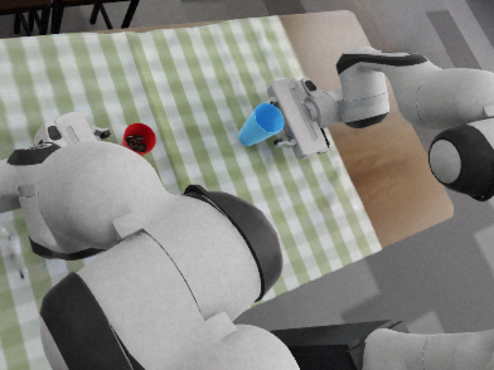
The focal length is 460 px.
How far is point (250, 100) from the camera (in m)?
1.17
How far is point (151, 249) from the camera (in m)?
0.36
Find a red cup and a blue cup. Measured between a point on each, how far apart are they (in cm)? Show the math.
Red cup: at (143, 128), depth ≈ 94.4 cm
Blue cup: at (261, 125), depth ≈ 109.3 cm
Difference in the image plane ≈ 26.9 cm
Depth difference = 109.3 - 94.4 = 14.9 cm
Total distance = √(difference in the image plane² + depth difference²) = √(26.9² + 14.9²) = 30.8 cm
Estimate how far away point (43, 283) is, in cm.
83.1
